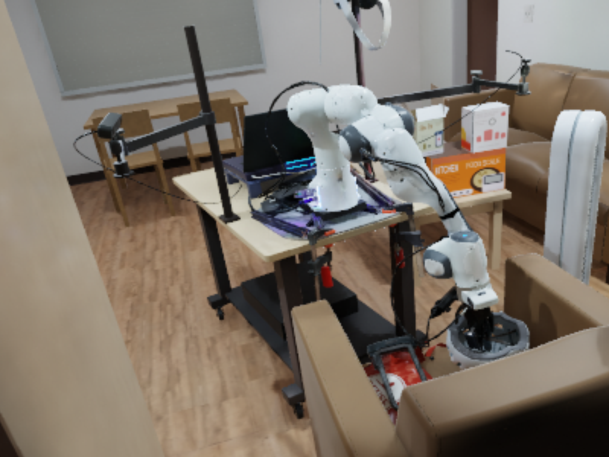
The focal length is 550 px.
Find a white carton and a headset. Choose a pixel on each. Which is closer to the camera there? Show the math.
White carton: pixel (475, 125), depth ~ 267.7 cm
Headset: pixel (349, 15), depth ~ 188.3 cm
Comparison: 188.3 < 267.7
Closer to the camera: headset
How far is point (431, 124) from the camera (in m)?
2.708
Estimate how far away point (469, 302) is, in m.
1.395
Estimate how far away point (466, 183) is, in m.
2.813
